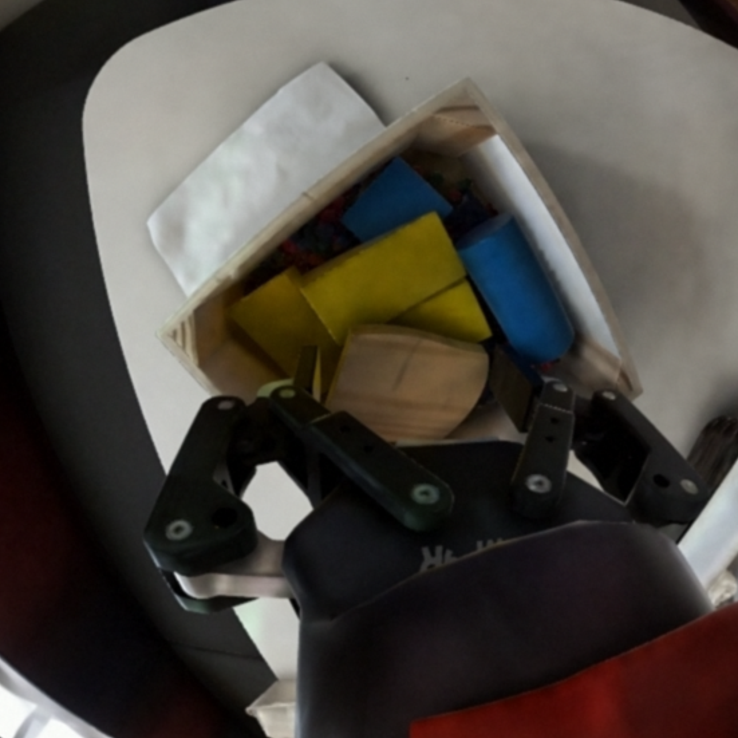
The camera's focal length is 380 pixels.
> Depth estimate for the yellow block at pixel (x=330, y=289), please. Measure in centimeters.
In this image, the depth of the yellow block at pixel (x=330, y=289) is roughly 14.4 cm.
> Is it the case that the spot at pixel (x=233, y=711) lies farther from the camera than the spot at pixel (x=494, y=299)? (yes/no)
yes
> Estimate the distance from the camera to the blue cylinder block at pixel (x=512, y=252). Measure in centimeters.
The scene depth at the blue cylinder block at pixel (x=512, y=252) is 13.3 cm.
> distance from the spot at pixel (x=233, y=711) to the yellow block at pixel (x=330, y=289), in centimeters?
As the crow flies, the spot at pixel (x=233, y=711) to the yellow block at pixel (x=330, y=289) is 169.5 cm.
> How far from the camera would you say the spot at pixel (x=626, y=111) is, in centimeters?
From where the picture was taken, the spot at pixel (x=626, y=111) is about 13.8 cm away.
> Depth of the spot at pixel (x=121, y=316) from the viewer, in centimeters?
The camera is separated from the spot at pixel (x=121, y=316) by 18.3 cm.
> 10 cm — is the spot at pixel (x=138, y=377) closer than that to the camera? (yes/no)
no
